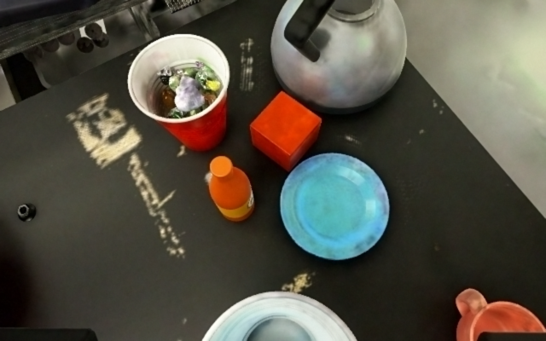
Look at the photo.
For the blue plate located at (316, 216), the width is 0.10 meters.
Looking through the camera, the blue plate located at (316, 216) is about 0.34 meters away.
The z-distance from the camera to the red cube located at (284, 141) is 0.32 meters.
